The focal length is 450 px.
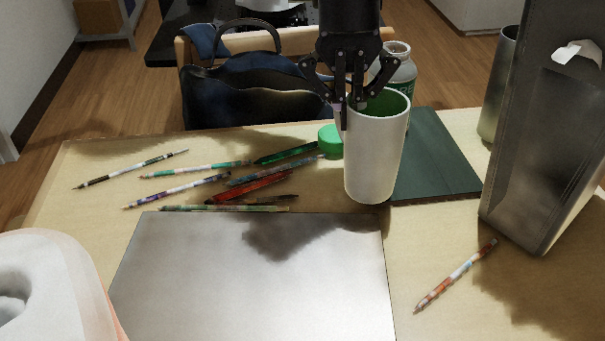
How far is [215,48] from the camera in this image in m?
0.891

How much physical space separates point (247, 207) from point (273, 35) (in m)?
0.369

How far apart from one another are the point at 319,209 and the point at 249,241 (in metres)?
0.129

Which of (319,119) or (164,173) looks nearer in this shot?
(164,173)

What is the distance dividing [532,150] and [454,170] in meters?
0.195

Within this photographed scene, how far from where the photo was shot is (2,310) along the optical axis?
0.237m

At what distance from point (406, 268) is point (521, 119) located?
0.774 ft

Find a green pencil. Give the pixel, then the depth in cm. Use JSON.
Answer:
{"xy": [241, 207], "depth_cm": 68.6}

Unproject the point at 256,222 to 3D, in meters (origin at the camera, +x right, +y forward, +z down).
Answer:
(-0.065, 0.643, 0.073)

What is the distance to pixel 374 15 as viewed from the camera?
0.527m

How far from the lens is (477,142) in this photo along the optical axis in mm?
815

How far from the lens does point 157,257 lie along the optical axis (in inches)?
23.45

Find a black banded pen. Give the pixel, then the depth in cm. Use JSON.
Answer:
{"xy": [132, 167], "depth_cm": 76.7}

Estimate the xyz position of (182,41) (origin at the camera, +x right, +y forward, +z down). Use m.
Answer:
(-0.249, 0.943, -0.268)

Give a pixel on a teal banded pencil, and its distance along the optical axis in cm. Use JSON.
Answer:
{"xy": [194, 168], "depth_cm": 76.1}

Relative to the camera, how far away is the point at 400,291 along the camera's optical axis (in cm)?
57.6

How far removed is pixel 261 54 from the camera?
89.6cm

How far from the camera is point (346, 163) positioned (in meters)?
0.639

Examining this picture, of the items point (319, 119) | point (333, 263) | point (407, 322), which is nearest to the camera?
point (407, 322)

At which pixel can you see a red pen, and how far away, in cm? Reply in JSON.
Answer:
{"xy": [272, 179], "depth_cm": 73.4}

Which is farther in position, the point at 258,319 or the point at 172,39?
the point at 172,39
